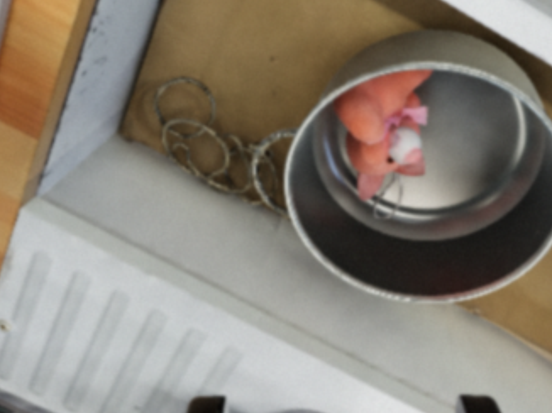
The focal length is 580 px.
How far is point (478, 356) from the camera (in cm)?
32.2
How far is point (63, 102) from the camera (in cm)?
22.4
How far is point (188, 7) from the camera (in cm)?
27.3
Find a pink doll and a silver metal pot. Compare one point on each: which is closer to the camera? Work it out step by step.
Pink doll: pixel (378, 112), depth: about 23.6 cm
Silver metal pot: pixel (518, 198), depth: about 28.7 cm
Compare the depths: 23.6 < 28.7
Closer to the camera: pink doll
